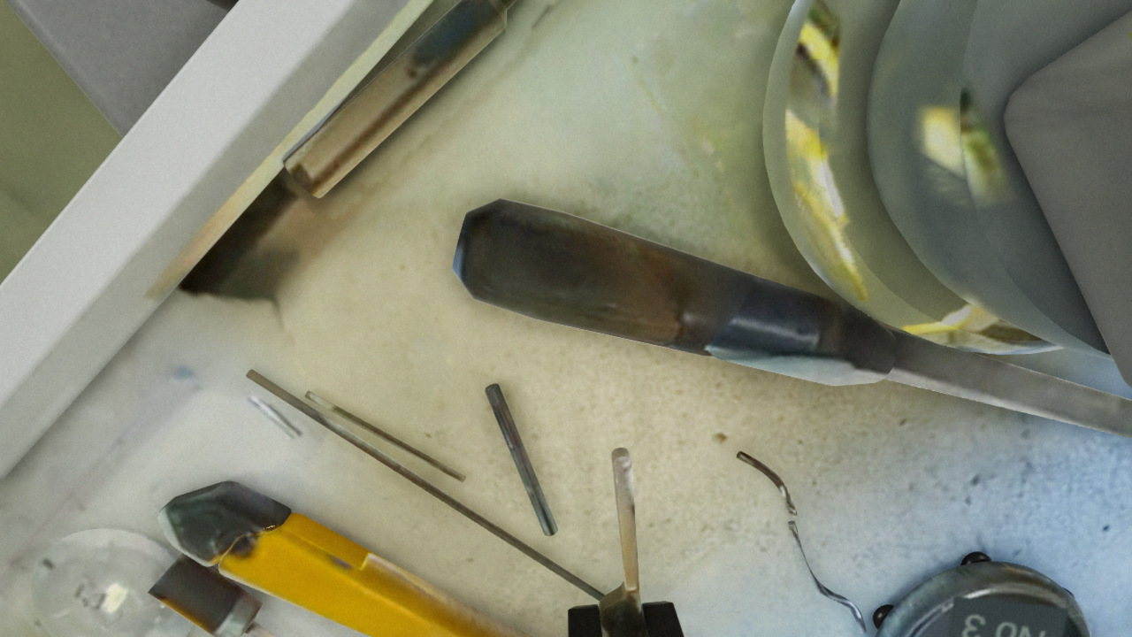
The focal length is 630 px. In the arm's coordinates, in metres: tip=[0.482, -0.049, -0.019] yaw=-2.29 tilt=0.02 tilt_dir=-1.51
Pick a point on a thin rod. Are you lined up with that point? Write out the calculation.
Thin rod: at (407, 447)
Spot straight below the gripper: (607, 546)
Offset right in the image ≈ -0.059 m
Offset up in the image ≈ 0.040 m
Image right, in the arm's axes = (cos(yaw), sin(yaw)) = (cos(-2.29), sin(-2.29)) = (-0.659, -0.752)
Image up, in the arm's axes = (-sin(yaw), cos(yaw)) = (0.752, -0.659)
Move = offset right × image right + offset up × image up = -0.059 × (-0.659, -0.752) + 0.040 × (0.752, -0.659) = (0.069, 0.018) m
Goal = tip + move = (0.482, -0.049) + (0.069, 0.018) = (0.551, -0.031) m
Distance to move = √(0.069² + 0.018²) = 0.071 m
Lined up (within 0.02 m)? 0.071 ≥ 0.02, so no
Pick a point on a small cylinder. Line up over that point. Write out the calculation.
Small cylinder: at (207, 608)
Spot straight below the gripper: (607, 546)
Offset right in the image ≈ -0.121 m
Offset up in the image ≈ -0.001 m
Image right, in the arm's axes = (cos(yaw), sin(yaw)) = (cos(-2.29), sin(-2.29)) = (-0.659, -0.752)
Image up, in the arm's axes = (-sin(yaw), cos(yaw)) = (0.752, -0.659)
Move = offset right × image right + offset up × image up = -0.121 × (-0.659, -0.752) + (-0.001) × (0.752, -0.659) = (0.079, 0.092) m
Goal = tip + move = (0.482, -0.049) + (0.079, 0.092) = (0.561, 0.043) m
Distance to move = √(0.079² + 0.092²) = 0.121 m
Lined up to begin with (within 0.02 m)? 0.121 ≥ 0.02, so no
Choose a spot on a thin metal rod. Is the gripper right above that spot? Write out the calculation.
Thin metal rod: at (512, 539)
Spot straight below the gripper: (607, 546)
Offset right in the image ≈ -0.031 m
Offset up in the image ≈ 0.006 m
Image right, in the arm's axes = (cos(yaw), sin(yaw)) = (cos(-2.29), sin(-2.29)) = (-0.659, -0.752)
Image up, in the arm's axes = (-sin(yaw), cos(yaw)) = (0.752, -0.659)
Move = offset right × image right + offset up × image up = -0.031 × (-0.659, -0.752) + 0.006 × (0.752, -0.659) = (0.025, 0.019) m
Goal = tip + move = (0.482, -0.049) + (0.025, 0.019) = (0.507, -0.030) m
Distance to move = √(0.025² + 0.019²) = 0.031 m
Lined up (within 0.02 m)? 0.031 ≥ 0.02, so no
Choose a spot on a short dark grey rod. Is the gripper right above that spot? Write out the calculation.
Short dark grey rod: at (519, 458)
Spot straight below the gripper: (607, 546)
Offset right in the image ≈ -0.025 m
Offset up in the image ≈ 0.035 m
Image right, in the arm's axes = (cos(yaw), sin(yaw)) = (cos(-2.29), sin(-2.29)) = (-0.659, -0.752)
Image up, in the arm's axes = (-sin(yaw), cos(yaw)) = (0.752, -0.659)
Move = offset right × image right + offset up × image up = -0.025 × (-0.659, -0.752) + 0.035 × (0.752, -0.659) = (0.043, -0.004) m
Goal = tip + move = (0.482, -0.049) + (0.043, -0.004) = (0.525, -0.053) m
Distance to move = √(0.043² + (-0.004)²) = 0.043 m
Lined up (within 0.02 m)? 0.043 ≥ 0.02, so no
